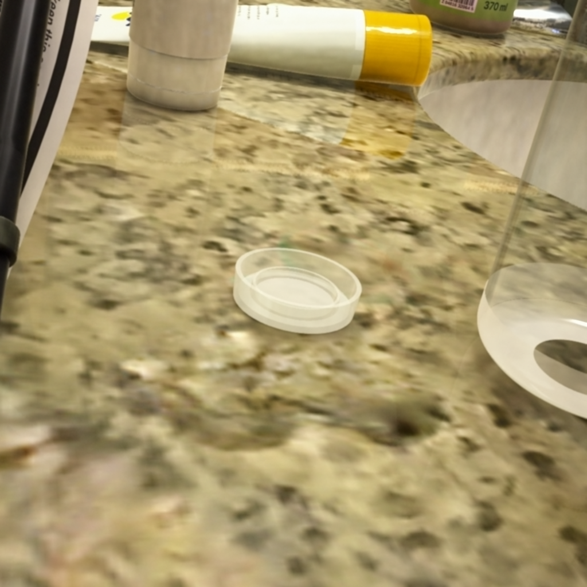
Tell me if the white tube at (339, 36) is nearer to the camera than 20cm.
No
Taking the spot at (58, 454) as the closer one, how much farther is the spot at (418, 419), in cm? Tell me briefly.
Estimated 3.1cm.
Kindly provide the distance between the spot at (253, 568) and the white tube at (339, 36). (Unit: cm) Answer in a sentence.
I get 29.8cm.
Who's farther from the camera here, the spot at (449, 34) or the spot at (253, 568)? Tell me briefly.
Probably the spot at (449, 34).
delta depth the spot at (203, 224) vs the spot at (555, 556), in cm? Tell me briefly.
Around 9.5cm deeper.
Where along the depth axis is the spot at (90, 11), counting from the camera, in cm? Answer in a sentence.
It's 20.5cm away.
Can you estimate how far the spot at (418, 419) is from the spot at (58, 454), in cm? Tell me briefly.
approx 7.6cm
